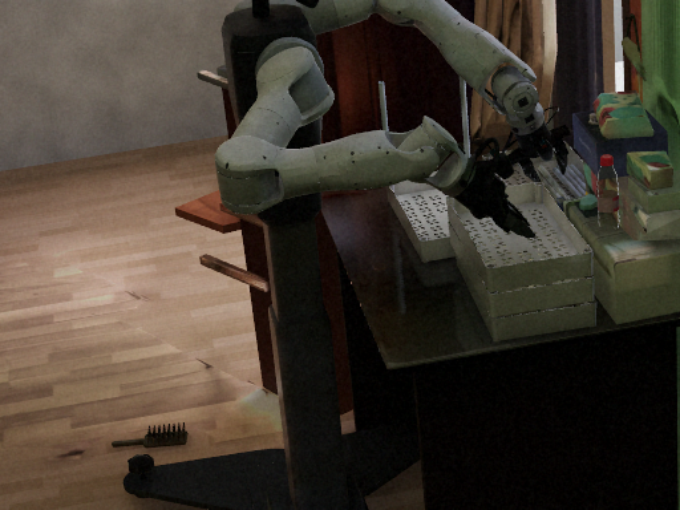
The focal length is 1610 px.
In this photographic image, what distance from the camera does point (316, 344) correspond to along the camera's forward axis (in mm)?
3400

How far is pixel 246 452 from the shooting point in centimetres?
401.4

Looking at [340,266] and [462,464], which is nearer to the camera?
[462,464]

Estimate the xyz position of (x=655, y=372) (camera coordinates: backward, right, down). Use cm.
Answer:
(-313.4, 61.6, 22.9)

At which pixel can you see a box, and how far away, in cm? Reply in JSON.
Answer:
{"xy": [663, 226], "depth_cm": 297.1}

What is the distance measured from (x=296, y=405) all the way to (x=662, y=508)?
0.794 metres

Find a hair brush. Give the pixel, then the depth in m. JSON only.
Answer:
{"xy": [157, 438], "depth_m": 4.167}

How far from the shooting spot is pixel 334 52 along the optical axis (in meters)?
3.799

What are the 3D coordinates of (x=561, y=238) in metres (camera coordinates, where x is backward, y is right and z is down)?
(-3.113, 0.429, -0.032)

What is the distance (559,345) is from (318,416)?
67.4cm

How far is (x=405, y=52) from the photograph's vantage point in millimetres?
3943

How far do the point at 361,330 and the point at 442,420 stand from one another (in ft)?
3.038

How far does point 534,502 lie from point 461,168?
30.84 inches

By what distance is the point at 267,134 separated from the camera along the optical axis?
111.63 inches

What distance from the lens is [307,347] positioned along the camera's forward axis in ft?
11.150

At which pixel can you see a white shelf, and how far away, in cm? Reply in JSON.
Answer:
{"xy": [581, 254], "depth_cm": 294.8}

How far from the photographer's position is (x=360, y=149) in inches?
108.47

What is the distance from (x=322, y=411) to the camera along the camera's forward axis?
11.381 feet

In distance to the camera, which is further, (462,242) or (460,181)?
(462,242)

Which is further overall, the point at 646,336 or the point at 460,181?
the point at 646,336

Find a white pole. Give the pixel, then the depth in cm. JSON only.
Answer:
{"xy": [466, 150], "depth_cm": 361.7}
